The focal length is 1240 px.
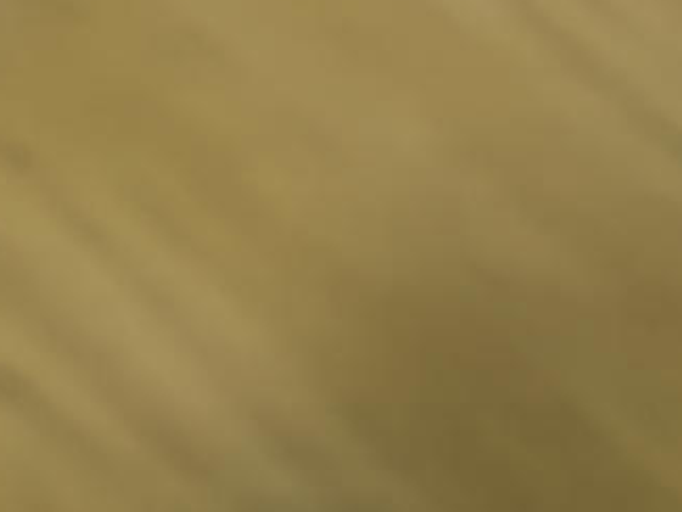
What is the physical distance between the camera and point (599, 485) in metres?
0.128

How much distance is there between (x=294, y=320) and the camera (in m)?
0.134

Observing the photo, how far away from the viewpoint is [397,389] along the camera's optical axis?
131 millimetres

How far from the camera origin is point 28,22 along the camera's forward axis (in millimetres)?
148

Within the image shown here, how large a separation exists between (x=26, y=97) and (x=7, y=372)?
0.034 m

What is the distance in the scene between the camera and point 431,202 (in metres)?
0.140

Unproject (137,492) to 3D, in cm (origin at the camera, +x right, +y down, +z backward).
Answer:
(-2.1, 2.4, -12.6)

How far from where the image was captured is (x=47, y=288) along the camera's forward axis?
0.441 ft

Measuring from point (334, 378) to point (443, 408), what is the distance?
1.2 cm

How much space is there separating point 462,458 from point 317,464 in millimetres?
15

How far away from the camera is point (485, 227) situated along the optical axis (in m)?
0.139

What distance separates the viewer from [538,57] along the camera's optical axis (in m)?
0.148

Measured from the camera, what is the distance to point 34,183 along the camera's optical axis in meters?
0.139

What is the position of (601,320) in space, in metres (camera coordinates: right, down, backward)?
(0.028, 0.007, -0.136)

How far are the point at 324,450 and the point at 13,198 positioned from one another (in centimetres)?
4.5

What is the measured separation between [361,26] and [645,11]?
1.35 inches

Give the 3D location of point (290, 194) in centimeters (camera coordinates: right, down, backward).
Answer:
(-0.6, -0.7, -14.0)
